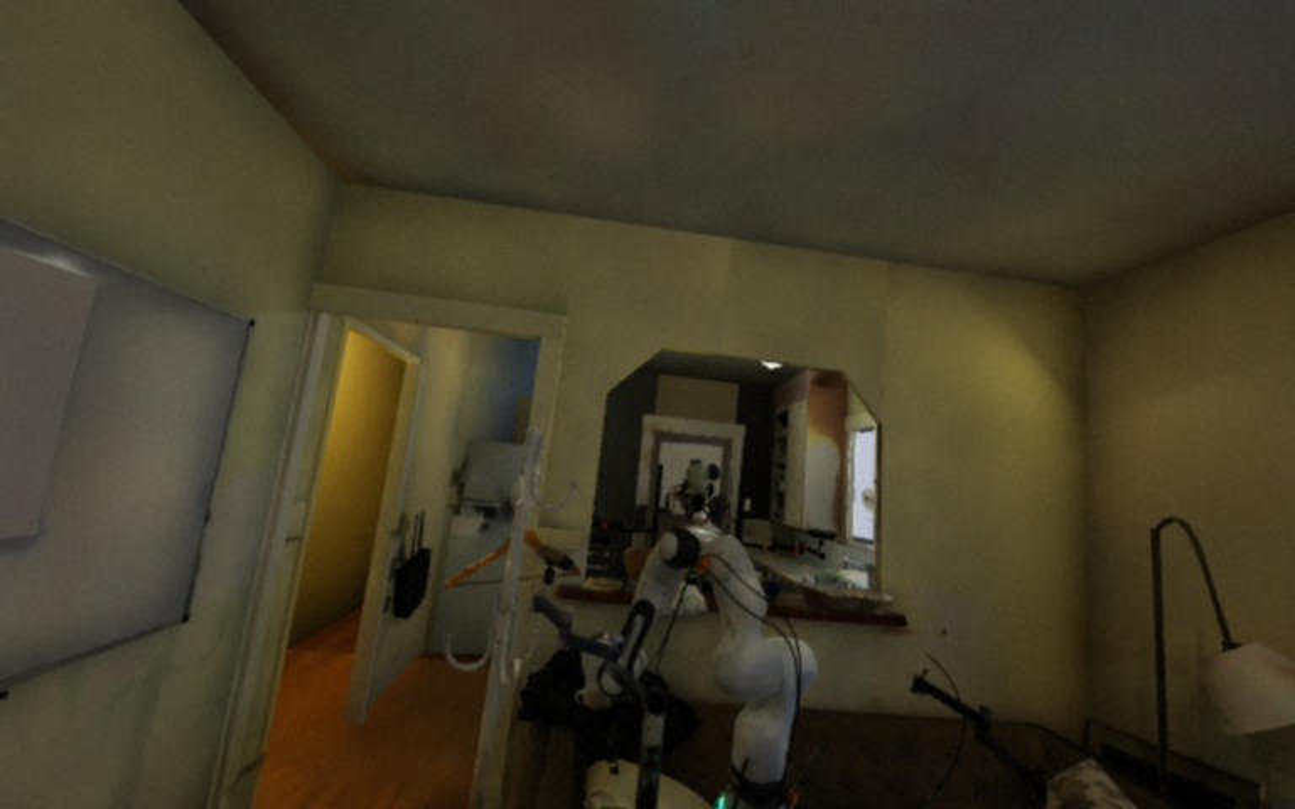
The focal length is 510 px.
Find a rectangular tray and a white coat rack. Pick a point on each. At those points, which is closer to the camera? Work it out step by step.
Rectangular tray: pixel (845, 604), depth: about 185.8 cm
White coat rack: pixel (505, 607), depth: about 140.3 cm
Compare the depths: 140.3 < 185.8
Closer to the camera: white coat rack
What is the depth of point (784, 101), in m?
1.382
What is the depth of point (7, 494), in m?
1.007
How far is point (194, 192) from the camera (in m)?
1.379
